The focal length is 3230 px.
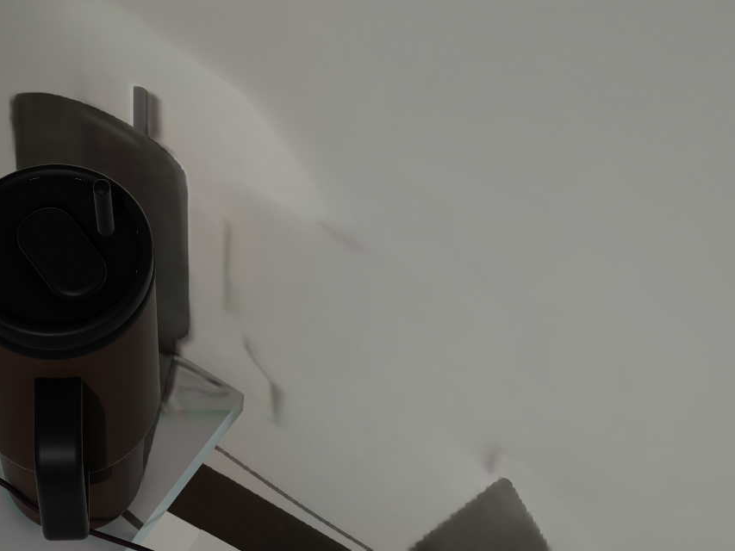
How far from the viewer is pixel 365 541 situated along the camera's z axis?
1943 millimetres

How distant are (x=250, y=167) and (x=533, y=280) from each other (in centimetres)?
17.0

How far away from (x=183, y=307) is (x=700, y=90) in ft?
1.789

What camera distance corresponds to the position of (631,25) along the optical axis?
4.378ft

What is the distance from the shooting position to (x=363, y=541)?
1945mm

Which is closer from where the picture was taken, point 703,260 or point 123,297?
point 703,260

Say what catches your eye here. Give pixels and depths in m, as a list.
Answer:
- brown tumbler (70, 404): 1.614 m

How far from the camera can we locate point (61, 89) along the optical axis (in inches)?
66.57

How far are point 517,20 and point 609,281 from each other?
7.20 inches

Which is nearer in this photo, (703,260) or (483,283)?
(703,260)

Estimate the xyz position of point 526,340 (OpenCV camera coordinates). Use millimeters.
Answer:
(79, 32, 1614)

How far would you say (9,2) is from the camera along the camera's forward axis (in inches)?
64.77

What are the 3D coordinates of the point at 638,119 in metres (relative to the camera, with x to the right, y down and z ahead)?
(0.117, -0.067, 1.389)

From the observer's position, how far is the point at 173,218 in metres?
1.737

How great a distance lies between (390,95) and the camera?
1.496 m

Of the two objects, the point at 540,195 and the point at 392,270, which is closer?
the point at 540,195

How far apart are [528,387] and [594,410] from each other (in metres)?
0.041

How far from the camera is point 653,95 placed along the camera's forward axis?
1367mm
